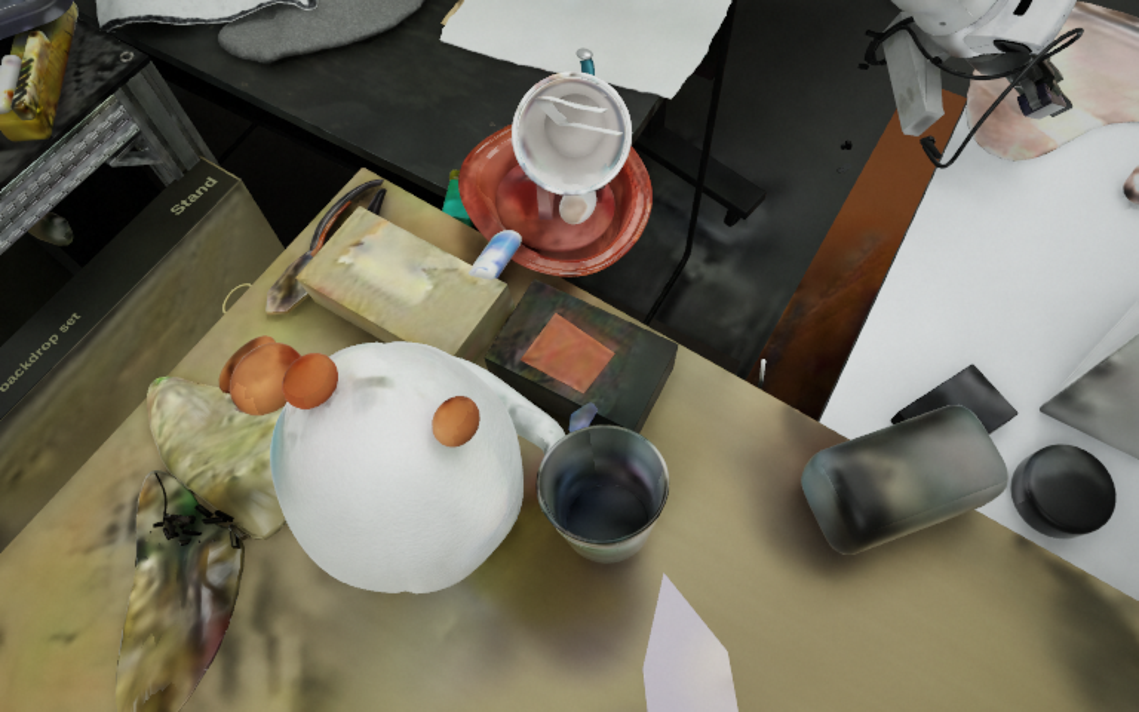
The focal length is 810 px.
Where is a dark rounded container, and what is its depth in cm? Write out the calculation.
Position in the image: (958, 466)
Edge pixels: (812, 511), (995, 444)
Apparent span = √((995 - 812)² + (511 - 444)²) = 195 px
True span ≈ 13.5 cm
Depth = focal length · true span / apparent span = 810 · 13.5 / 195 = 56.1 cm
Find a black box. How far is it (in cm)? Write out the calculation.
Position in the image: (571, 341)
Edge pixels: (503, 327), (655, 403)
Apparent span = √((655 - 503)² + (403 - 327)²) = 170 px
True span ≈ 13.8 cm
Depth = focal length · true span / apparent span = 810 · 13.8 / 170 = 65.8 cm
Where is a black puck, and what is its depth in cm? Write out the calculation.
Position in the image: (1056, 490)
Edge pixels: (1019, 514), (1107, 470)
Apparent span = √((1107 - 1019)² + (514 - 470)²) = 98 px
True span ≈ 8.4 cm
Depth = focal length · true span / apparent span = 810 · 8.4 / 98 = 69.4 cm
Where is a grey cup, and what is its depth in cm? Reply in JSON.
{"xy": [623, 469], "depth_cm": 60.6}
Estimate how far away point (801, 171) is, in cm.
171.4
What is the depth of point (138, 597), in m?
0.62
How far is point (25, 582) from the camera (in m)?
0.63
